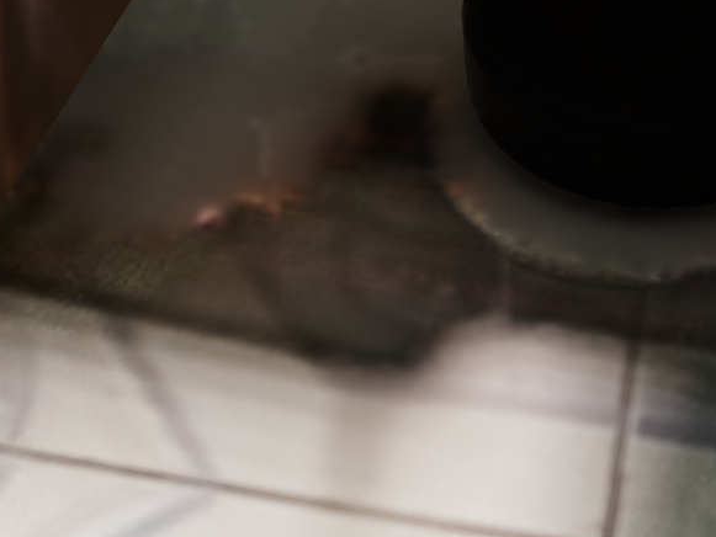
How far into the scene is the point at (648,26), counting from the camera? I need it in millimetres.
492
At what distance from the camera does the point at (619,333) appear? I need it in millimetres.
471
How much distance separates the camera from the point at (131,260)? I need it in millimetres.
519
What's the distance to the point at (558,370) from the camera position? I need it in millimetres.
463
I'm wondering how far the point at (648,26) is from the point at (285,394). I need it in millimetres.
202
